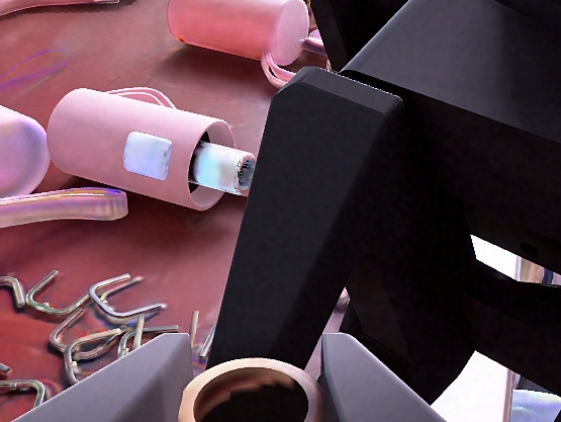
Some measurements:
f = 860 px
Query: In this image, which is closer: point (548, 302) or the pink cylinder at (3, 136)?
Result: Point (548, 302).
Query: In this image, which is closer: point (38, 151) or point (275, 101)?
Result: Point (275, 101).
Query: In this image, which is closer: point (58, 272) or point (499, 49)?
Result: Point (499, 49).
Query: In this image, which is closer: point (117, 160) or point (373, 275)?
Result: Point (373, 275).
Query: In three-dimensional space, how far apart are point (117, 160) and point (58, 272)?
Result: Around 43 millimetres.
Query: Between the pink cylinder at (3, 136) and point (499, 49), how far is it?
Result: Around 214 millimetres.
